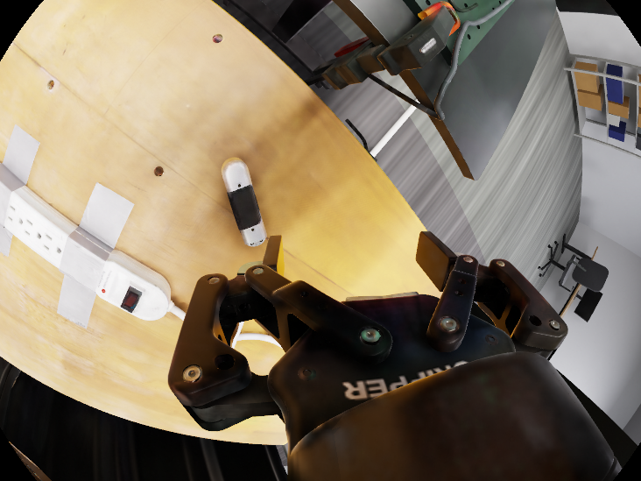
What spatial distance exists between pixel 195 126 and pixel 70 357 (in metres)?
0.365

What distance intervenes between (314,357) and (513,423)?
55 mm

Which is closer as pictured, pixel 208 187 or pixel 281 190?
pixel 208 187

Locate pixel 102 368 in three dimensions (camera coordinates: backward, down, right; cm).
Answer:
(-24.5, 18.3, -31.8)

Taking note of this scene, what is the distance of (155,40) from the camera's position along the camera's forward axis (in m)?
0.143

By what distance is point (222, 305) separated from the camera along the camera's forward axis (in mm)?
98

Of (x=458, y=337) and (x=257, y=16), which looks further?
(x=257, y=16)

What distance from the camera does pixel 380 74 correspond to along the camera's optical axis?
3.122 ft

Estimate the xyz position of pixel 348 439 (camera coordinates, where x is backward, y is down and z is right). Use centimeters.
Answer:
(-3.1, 3.1, 0.4)

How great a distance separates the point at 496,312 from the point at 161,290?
27.2 cm

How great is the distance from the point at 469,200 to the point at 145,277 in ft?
5.872

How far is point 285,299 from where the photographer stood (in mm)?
83

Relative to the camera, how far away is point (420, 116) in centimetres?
111.4

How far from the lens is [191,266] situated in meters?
0.248

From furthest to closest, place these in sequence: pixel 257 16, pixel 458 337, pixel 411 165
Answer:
pixel 411 165 → pixel 257 16 → pixel 458 337

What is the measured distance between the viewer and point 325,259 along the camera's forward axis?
311 mm

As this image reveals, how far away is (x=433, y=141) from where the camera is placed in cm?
120.8
